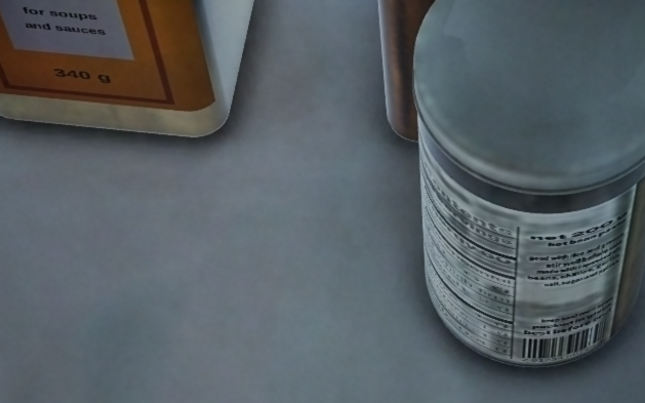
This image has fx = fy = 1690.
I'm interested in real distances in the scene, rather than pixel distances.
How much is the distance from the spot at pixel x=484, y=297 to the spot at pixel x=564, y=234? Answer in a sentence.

The estimated distance from the spot at pixel x=564, y=234 to the spot at pixel x=484, y=297 is 0.043 meters.

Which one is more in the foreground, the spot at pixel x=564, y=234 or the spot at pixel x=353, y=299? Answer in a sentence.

Checking the spot at pixel x=564, y=234 against the spot at pixel x=353, y=299, the one with less depth is the spot at pixel x=564, y=234.

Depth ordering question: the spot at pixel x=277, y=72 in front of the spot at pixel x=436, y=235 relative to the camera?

No.

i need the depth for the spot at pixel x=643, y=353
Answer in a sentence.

The distance between the lens and the spot at pixel x=643, y=353 is 0.453 meters.

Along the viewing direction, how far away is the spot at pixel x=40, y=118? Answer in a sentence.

The distance between the lens and the spot at pixel x=40, y=118 is 0.496 meters.

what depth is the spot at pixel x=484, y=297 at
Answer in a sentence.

Seen from the camera, the spot at pixel x=484, y=297 lies at a depth of 0.421 meters.

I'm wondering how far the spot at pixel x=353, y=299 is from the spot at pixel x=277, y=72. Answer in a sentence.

The spot at pixel x=353, y=299 lies at a distance from the spot at pixel x=277, y=72 of about 0.080 meters.

